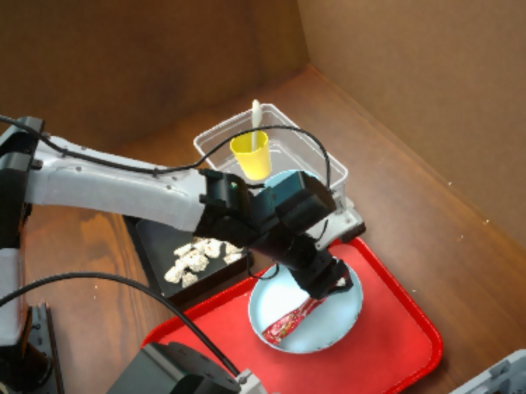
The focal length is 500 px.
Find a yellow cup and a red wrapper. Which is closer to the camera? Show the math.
Yellow cup: at (255, 167), depth ≈ 101.3 cm
Red wrapper: at (274, 331), depth ≈ 78.0 cm
Comparison: 78.0 < 101.3
Closer to the camera: red wrapper
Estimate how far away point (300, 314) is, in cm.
79.6
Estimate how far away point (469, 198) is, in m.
0.931
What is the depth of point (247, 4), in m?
1.193
